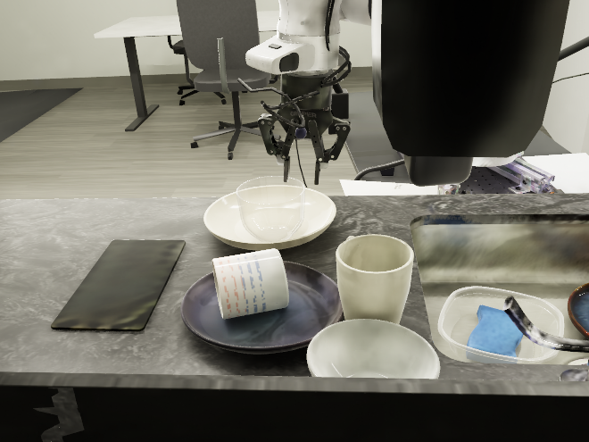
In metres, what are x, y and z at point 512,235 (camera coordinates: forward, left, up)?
(1.033, -0.390, -0.026)

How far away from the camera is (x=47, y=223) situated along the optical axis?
107.1cm

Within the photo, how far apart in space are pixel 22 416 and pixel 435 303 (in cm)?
68.8

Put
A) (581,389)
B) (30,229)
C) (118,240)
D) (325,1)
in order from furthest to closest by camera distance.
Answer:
(30,229)
(118,240)
(325,1)
(581,389)

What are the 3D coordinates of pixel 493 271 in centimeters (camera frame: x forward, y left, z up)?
(106.4, -36.6, -9.2)

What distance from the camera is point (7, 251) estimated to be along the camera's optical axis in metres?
0.983

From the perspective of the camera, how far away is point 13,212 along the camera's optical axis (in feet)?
3.678

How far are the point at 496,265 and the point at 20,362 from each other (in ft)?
2.635

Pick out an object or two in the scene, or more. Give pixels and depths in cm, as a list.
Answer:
- black rectangular slab (121, 278): 87.8 cm
- cream mug (377, 278): 65.8 cm
- clear bowl (274, 216): 88.9 cm
- white mug (261, 273): 73.6 cm

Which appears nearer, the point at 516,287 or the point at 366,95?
the point at 516,287

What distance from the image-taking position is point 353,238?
730 millimetres

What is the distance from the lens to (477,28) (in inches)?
14.85

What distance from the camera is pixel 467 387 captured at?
51.2 centimetres

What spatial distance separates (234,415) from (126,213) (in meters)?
0.646

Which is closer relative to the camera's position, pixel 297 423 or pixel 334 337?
pixel 297 423

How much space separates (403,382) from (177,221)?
25.11 inches

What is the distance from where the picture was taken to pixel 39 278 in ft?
2.952

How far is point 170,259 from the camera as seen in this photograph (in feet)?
3.022
